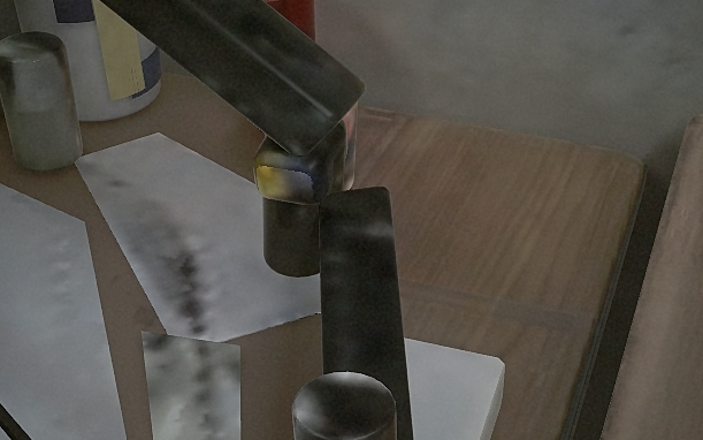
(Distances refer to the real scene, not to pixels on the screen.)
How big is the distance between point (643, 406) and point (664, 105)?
13.58 inches

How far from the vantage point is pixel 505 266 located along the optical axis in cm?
79.3

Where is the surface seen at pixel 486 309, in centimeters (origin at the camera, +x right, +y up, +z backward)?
(8.9, -5.9, -75.6)

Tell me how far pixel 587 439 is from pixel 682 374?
1.601 feet

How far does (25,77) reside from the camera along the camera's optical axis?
85.0cm

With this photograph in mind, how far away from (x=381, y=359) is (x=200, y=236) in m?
0.301

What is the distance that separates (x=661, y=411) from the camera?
60.0 centimetres

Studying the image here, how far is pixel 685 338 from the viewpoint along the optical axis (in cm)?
64.7

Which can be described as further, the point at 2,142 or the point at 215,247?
the point at 2,142

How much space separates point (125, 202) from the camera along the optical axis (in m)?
0.862

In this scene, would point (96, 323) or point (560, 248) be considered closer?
point (96, 323)

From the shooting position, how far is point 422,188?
87.5cm

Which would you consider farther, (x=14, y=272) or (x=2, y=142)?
(x=2, y=142)

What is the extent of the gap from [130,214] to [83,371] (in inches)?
6.70

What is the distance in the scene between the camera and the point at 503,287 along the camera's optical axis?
0.775 m

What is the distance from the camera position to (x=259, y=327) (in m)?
0.741

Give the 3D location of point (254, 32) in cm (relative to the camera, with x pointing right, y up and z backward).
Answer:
(-5.1, 9.9, -60.7)
